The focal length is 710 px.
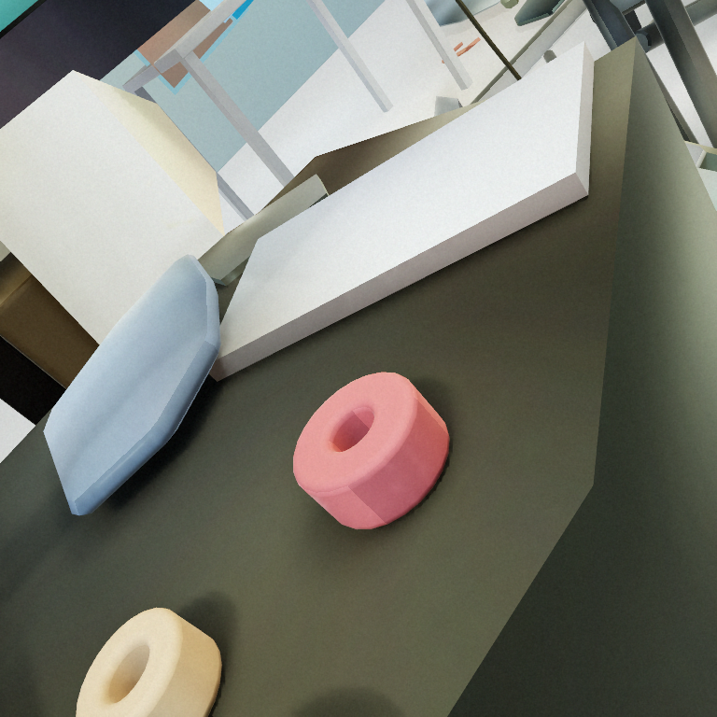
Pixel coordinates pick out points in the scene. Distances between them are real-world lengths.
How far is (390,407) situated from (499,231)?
0.248 feet

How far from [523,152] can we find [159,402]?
136 millimetres

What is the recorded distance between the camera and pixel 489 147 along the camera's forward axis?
0.229 m

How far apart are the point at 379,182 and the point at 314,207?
0.124 ft

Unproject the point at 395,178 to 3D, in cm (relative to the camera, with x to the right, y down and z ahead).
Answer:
(1.4, -6.6, 26.1)

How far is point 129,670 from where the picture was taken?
0.503ft

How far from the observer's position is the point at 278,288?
258 mm

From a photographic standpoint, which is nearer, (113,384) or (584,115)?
(584,115)

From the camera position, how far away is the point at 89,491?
8.64 inches

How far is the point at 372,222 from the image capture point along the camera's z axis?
0.246m

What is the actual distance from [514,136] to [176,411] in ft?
0.449

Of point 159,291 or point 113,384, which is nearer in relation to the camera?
point 113,384

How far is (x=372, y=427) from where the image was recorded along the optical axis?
0.489ft

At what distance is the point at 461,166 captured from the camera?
232mm

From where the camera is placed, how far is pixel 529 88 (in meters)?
0.242

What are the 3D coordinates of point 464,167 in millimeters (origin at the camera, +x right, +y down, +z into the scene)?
(34, -62, 231)

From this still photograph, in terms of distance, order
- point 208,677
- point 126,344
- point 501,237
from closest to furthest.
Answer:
point 208,677, point 501,237, point 126,344
